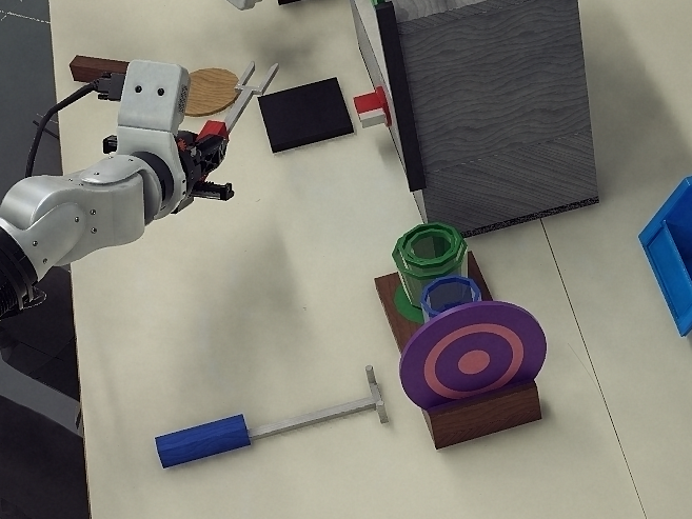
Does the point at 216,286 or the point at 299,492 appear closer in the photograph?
the point at 299,492

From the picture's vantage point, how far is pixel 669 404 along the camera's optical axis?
59.89 inches

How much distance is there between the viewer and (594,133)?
1.766 m

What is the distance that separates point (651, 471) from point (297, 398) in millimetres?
289

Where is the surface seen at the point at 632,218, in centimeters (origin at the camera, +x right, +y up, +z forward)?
(23.8, 3.4, 167.8)

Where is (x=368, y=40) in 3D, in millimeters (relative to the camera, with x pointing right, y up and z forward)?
(20, 194, 1786)

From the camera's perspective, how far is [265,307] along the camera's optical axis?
167.2cm

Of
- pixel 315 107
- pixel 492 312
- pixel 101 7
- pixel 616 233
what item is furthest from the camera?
pixel 101 7

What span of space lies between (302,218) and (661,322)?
0.339 meters

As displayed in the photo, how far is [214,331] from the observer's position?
5.452ft

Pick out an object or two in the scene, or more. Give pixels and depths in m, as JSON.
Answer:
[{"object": "fork", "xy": [230, 122], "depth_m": 1.692}, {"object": "roundel", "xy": [429, 372], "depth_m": 1.489}, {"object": "brown wooden stand", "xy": [468, 414], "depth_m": 1.509}, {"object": "slab", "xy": [310, 111], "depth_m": 1.840}, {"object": "beaker", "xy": [420, 268], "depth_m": 1.589}]

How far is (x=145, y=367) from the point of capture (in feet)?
5.391

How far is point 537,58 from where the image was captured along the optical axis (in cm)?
158.6

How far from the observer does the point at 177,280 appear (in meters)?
1.715

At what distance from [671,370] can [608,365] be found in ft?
0.160

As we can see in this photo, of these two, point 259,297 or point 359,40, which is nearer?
point 259,297

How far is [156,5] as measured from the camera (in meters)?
2.021

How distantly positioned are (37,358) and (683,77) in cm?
69.6
